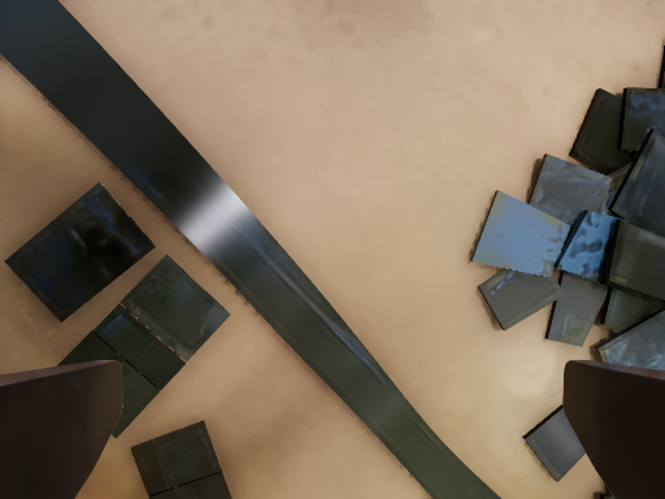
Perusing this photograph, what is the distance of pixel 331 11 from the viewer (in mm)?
188

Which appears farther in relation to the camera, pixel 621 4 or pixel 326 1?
pixel 621 4

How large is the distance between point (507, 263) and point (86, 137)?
14.9 centimetres

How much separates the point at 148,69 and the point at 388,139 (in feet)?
0.271

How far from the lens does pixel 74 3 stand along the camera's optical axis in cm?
17.0

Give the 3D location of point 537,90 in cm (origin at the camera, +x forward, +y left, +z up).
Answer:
(20.7, -7.7, 6.0)

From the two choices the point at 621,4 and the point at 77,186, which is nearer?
the point at 77,186

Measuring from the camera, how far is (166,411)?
182 mm

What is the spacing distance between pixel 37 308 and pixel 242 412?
0.240ft

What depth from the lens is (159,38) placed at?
0.176 m

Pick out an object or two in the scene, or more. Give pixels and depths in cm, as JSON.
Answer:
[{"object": "dark square tile", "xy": [169, 293], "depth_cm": 17.8}, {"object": "long dark strip", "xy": [213, 204], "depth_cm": 18.0}]

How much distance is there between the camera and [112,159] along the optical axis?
172 millimetres

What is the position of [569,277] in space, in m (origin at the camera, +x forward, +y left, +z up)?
(0.211, -0.090, -0.011)

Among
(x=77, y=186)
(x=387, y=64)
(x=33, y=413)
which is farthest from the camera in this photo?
(x=387, y=64)

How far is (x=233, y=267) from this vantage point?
0.182 meters

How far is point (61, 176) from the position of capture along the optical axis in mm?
171

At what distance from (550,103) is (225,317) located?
14.3cm

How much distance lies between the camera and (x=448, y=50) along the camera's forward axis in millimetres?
198
